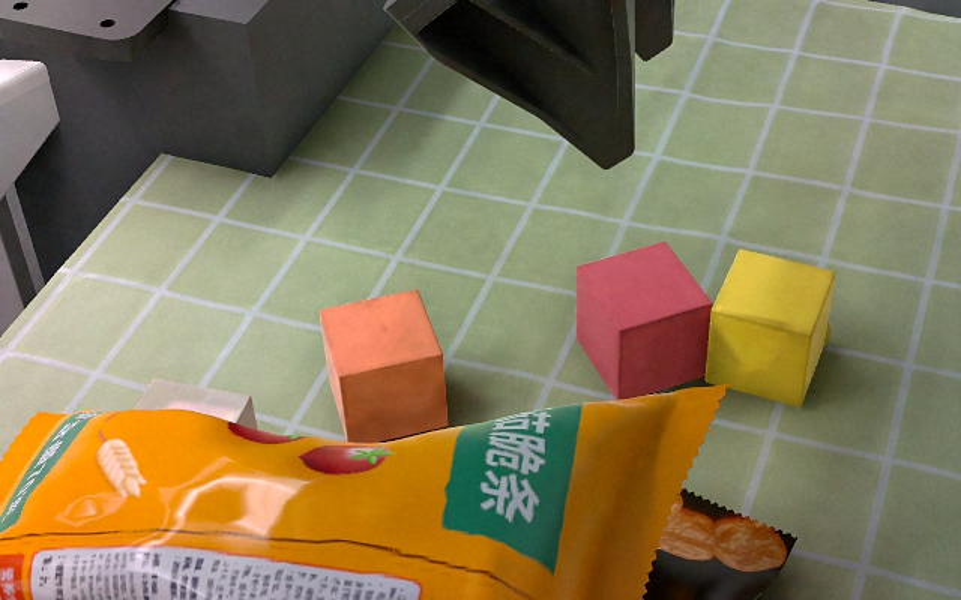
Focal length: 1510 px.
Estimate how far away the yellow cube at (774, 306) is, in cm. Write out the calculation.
Physical span ≈ 4.8 cm
Endpoints: (753, 394), (786, 259)
Span in the image = √((786 - 753)² + (394 - 259)²) = 139 px
Depth = focal length · physical span / span in the image = 1510 · 4.8 / 139 = 52.1 cm
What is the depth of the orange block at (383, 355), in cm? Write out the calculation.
Physical span ≈ 4.8 cm
Endpoints: (371, 298), (400, 436)
Span in the image = √((400 - 371)² + (436 - 298)²) = 141 px
Depth = focal length · physical span / span in the image = 1510 · 4.8 / 141 = 51.4 cm
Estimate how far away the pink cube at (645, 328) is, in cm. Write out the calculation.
Physical span ≈ 5.0 cm
Endpoints: (624, 252), (663, 388)
Span in the image = √((663 - 624)² + (388 - 252)²) = 141 px
Depth = focal length · physical span / span in the image = 1510 · 5.0 / 141 = 53.5 cm
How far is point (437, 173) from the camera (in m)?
0.631
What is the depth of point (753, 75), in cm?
67.6
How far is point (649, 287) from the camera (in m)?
0.519
